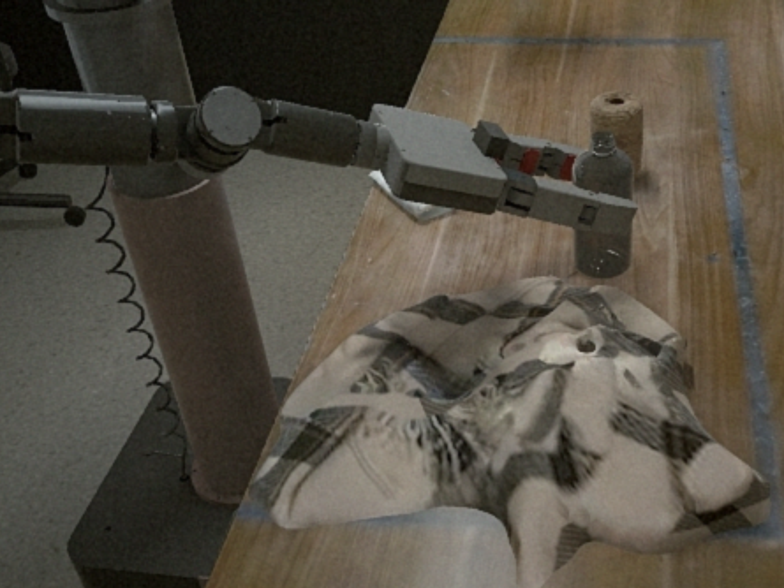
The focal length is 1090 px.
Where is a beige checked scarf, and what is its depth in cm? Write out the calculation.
Pixel: (476, 402)
Endpoints: (261, 508), (685, 386)
Apparent span = √((685 − 261)² + (508 − 386)²) = 441 px
True span ≈ 41.5 cm
Distance = focal length × true span / apparent span = 1090 × 41.5 / 441 = 102.6 cm
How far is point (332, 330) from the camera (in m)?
1.210
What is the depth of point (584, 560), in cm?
93.9
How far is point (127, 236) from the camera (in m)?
1.557
